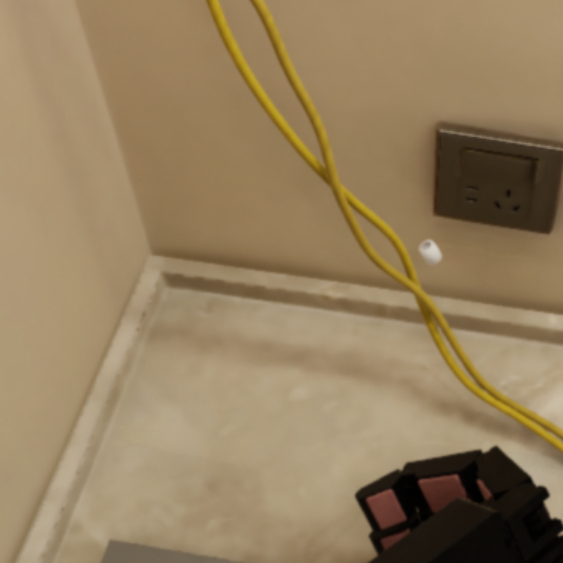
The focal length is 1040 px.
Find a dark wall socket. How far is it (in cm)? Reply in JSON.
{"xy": [480, 185], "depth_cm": 74.7}
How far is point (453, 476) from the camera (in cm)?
63.0
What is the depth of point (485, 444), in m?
0.80
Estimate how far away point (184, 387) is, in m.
0.83
